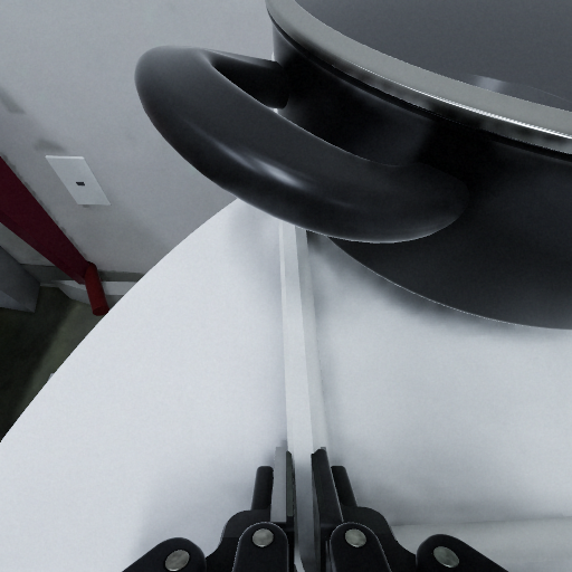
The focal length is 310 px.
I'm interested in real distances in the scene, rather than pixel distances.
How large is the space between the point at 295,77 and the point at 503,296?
114mm

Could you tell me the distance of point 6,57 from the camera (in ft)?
1.525

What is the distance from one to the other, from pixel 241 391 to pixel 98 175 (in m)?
0.665

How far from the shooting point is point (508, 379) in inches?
5.90

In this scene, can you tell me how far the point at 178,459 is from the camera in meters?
0.132

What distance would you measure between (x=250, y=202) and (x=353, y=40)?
63mm

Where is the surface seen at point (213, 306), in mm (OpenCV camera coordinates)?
(-41, 12, 175)

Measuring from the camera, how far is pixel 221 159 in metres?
0.063

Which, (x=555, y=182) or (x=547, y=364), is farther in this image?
(x=547, y=364)

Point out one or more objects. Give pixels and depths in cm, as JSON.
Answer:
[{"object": "black pot", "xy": [412, 170], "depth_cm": 8.3}]

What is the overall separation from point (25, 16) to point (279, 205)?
612mm

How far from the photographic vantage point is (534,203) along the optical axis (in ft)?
0.272

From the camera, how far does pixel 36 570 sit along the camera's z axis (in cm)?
11.2

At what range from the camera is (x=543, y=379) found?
0.150 meters

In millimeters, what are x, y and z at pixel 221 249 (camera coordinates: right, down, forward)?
(-41, -23, 199)

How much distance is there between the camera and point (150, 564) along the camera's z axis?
0.216 feet

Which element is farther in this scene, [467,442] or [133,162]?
[133,162]

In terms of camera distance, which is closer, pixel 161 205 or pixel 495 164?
pixel 495 164
